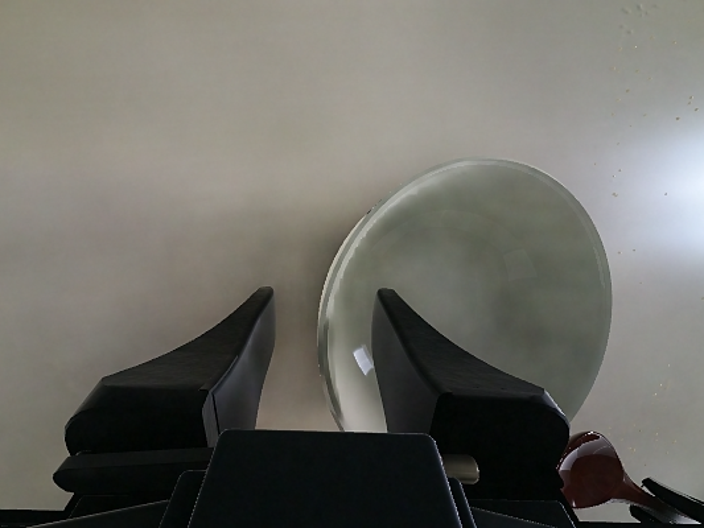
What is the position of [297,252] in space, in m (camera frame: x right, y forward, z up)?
(-0.026, 0.151, 0.005)

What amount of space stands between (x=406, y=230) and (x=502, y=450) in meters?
0.103

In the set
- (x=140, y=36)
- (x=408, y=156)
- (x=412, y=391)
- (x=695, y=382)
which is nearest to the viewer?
(x=412, y=391)

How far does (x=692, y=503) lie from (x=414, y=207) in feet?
0.682

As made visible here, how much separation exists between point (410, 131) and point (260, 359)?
0.127 m

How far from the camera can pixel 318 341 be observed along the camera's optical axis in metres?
0.102

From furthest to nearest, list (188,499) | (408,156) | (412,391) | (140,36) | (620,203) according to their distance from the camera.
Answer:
(620,203)
(408,156)
(140,36)
(412,391)
(188,499)

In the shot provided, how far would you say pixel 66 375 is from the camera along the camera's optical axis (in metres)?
0.126

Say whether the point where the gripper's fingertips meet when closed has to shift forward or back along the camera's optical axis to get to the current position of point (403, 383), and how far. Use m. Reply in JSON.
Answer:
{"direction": "back", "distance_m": 0.044}

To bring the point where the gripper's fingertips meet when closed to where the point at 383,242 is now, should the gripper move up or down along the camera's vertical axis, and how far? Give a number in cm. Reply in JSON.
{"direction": "up", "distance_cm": 2.7}

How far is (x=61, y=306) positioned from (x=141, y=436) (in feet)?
0.352

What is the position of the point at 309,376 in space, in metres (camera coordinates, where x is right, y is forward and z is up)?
(-0.021, 0.160, -0.055)

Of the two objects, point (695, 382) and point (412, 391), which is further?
point (695, 382)

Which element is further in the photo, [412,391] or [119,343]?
[119,343]

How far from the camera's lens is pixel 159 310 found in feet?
0.441

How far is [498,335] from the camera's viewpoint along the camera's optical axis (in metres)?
0.171

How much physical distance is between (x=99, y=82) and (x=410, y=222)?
0.448 ft

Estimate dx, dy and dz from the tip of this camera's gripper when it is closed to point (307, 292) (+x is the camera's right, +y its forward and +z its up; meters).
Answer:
(-0.011, 0.028, 0.004)

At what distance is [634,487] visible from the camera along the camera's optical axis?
186 mm

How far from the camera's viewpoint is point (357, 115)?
0.154 metres

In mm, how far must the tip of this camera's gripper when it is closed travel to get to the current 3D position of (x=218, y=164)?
76

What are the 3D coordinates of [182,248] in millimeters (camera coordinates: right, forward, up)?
(-72, 135, 7)

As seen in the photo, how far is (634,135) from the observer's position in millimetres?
211

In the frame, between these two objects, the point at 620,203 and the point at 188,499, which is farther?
the point at 620,203

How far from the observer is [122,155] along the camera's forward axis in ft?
0.406

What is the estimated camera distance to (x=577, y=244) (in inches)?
5.50

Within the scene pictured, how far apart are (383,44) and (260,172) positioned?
0.273ft
